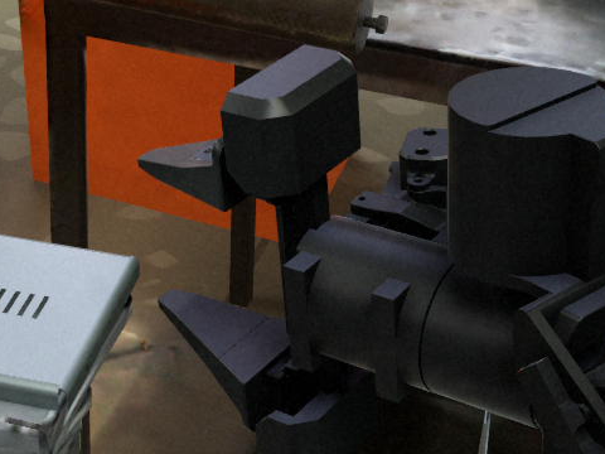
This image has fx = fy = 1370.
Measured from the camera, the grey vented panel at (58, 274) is 64.6 centimetres away.
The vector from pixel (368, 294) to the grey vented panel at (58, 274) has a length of 18.4 centimetres.
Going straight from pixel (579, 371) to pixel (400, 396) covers 10.1 centimetres.
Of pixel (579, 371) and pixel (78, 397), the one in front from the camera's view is pixel (579, 371).
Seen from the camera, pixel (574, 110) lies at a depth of 46.8 centimetres.
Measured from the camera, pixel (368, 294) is 52.7 centimetres away.
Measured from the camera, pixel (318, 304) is 53.9 centimetres away.
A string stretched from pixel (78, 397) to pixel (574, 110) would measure 26.4 centimetres.
